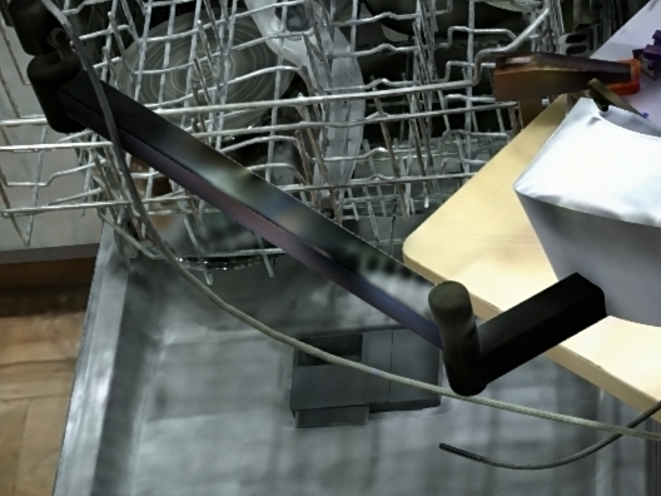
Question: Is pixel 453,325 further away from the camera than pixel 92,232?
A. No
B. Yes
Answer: A. No

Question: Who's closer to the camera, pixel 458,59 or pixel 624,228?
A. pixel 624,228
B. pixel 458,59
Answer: A. pixel 624,228

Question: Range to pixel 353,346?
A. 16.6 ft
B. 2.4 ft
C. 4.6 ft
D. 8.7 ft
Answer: D. 8.7 ft

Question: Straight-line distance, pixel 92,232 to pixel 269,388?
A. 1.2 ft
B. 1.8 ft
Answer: A. 1.2 ft

